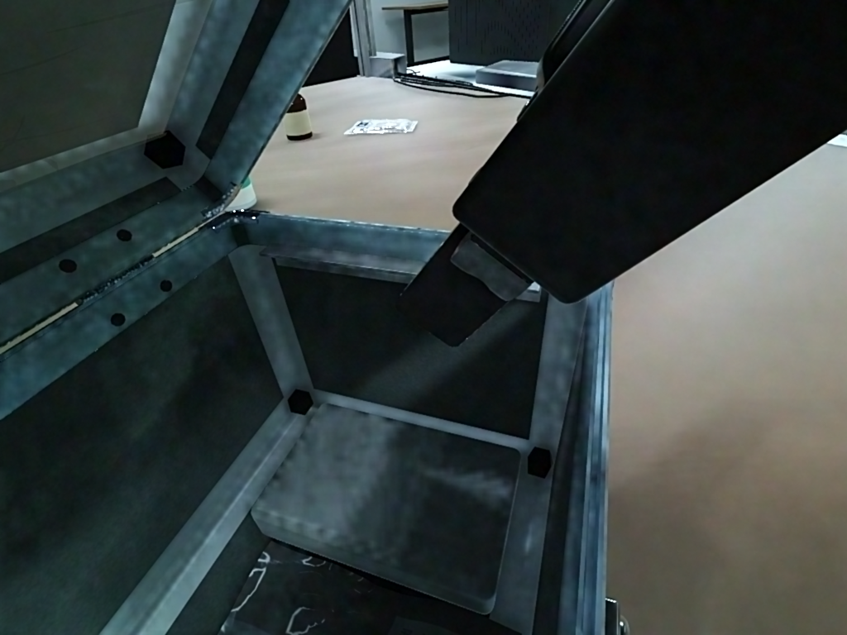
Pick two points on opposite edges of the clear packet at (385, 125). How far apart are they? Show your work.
True span ≈ 11.4 cm
Edge pixels: (353, 126), (415, 125)
Apparent span = √((415 - 353)² + (126 - 125)²) = 62 px
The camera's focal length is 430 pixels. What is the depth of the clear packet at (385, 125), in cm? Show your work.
Depth = focal length × true span / apparent span = 430 × 11.4 / 62 = 79.1 cm
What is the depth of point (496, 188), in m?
0.063
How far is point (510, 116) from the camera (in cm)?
77.0
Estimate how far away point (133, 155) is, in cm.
16.3
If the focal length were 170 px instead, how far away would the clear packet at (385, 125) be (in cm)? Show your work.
Depth = focal length × true span / apparent span = 170 × 11.4 / 62 = 31.3 cm
